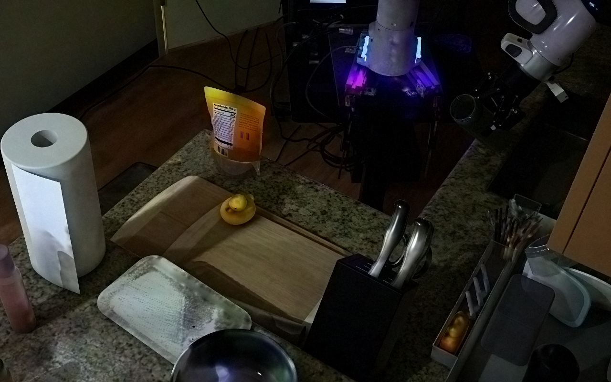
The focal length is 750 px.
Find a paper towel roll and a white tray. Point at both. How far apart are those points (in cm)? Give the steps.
Paper towel roll: at (53, 204), depth ≈ 116.9 cm
White tray: at (150, 313), depth ≈ 129.6 cm
Offset across the image ≈ 22.8 cm
Depth offset = 129.6 − 116.9 = 12.7 cm
Straight-line distance = √(offset across the image² + depth offset²) = √(22.8² + 12.7²) = 26.1 cm
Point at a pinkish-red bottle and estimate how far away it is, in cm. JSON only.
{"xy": [12, 294], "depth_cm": 118.1}
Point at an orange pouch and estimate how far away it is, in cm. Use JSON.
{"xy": [230, 123], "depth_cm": 165.2}
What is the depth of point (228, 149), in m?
1.68
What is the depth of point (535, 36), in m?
1.56
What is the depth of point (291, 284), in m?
1.46
